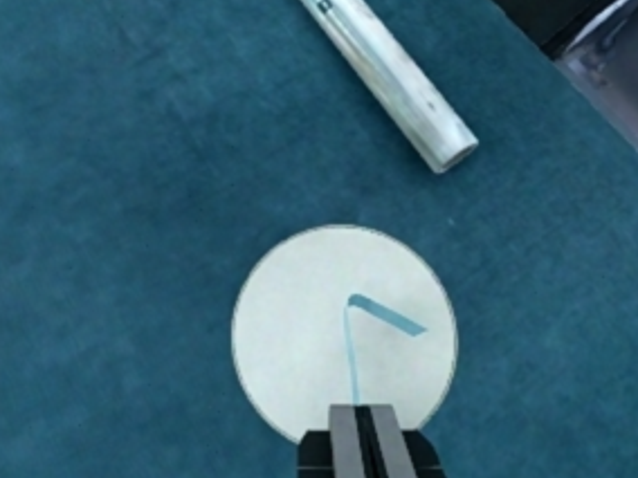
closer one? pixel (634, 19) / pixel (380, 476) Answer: Pixel (380, 476).
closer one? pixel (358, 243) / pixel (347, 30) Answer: Pixel (358, 243).
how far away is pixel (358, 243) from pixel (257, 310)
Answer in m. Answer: 0.039 m.
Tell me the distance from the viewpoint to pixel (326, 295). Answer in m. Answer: 0.161 m.
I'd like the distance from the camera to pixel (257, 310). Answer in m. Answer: 0.158 m.
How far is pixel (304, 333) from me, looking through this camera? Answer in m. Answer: 0.157 m.
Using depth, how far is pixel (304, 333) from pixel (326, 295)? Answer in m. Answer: 0.014 m.
